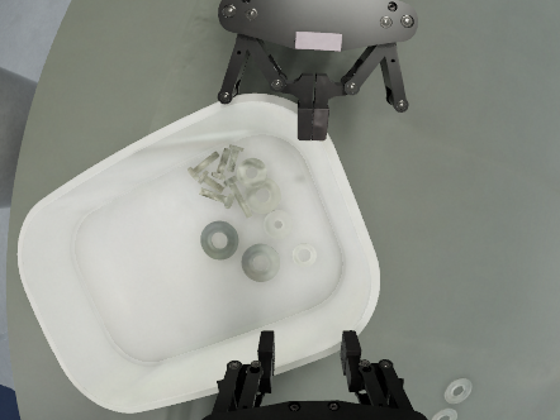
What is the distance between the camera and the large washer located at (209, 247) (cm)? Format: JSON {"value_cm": 24.3}
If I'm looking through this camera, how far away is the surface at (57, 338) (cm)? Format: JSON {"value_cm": 19.8}
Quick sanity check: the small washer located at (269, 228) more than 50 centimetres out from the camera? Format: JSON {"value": false}
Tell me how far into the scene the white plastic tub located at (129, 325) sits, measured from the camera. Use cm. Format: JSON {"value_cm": 25.4}
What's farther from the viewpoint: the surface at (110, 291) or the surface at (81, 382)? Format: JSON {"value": "surface at (110, 291)"}
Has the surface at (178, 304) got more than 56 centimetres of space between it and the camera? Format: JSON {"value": false}
